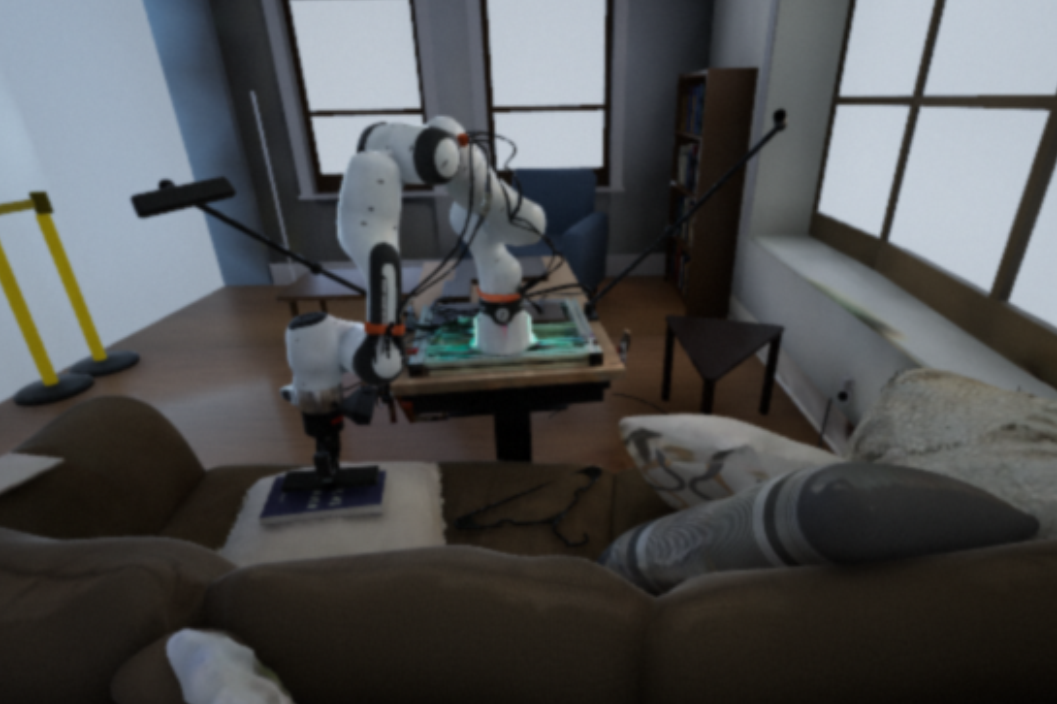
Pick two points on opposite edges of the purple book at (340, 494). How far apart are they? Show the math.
Physical size: about 22.7 cm
Opposite edges: (266, 501), (383, 491)
Apparent size = sqrt((383 - 266)^2 + (501 - 491)^2) = 117 px
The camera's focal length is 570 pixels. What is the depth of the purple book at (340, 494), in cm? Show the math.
Depth = focal length * physical size / apparent size = 570 * 22.7 / 117 = 110.6 cm
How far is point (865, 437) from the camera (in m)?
1.239
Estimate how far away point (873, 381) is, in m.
2.125
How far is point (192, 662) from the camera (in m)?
0.551
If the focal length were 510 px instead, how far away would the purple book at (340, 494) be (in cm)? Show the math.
Depth = focal length * physical size / apparent size = 510 * 22.7 / 117 = 98.9 cm
